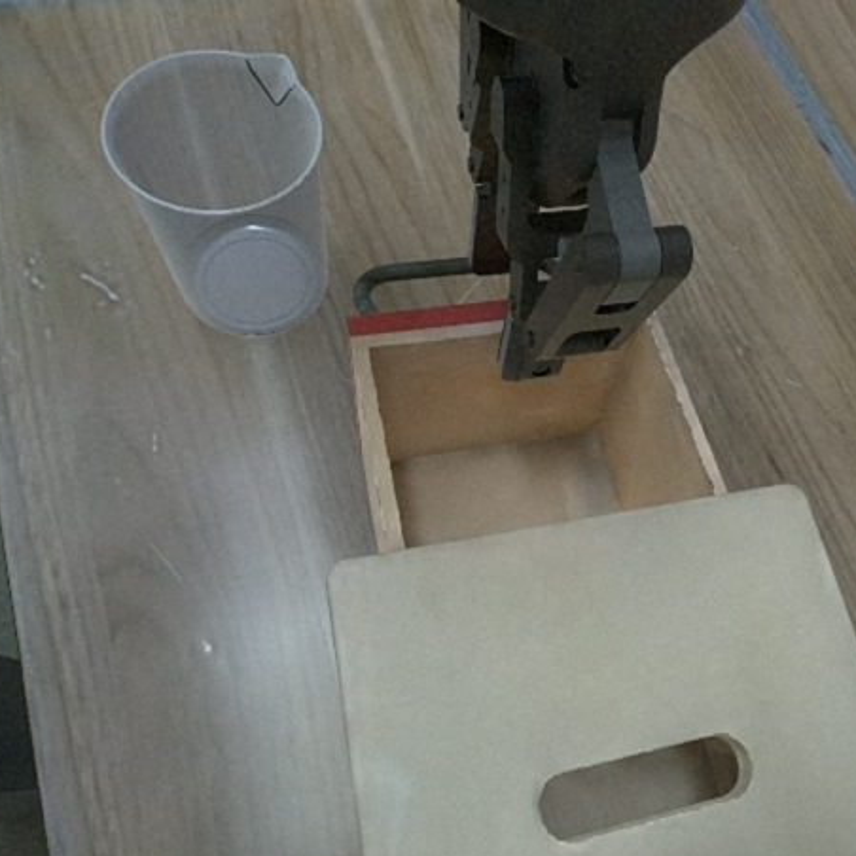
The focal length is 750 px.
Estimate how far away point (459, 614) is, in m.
0.207
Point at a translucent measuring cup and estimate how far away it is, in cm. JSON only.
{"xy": [220, 125], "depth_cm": 31.3}
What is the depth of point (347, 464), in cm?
33.4
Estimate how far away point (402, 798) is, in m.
0.189
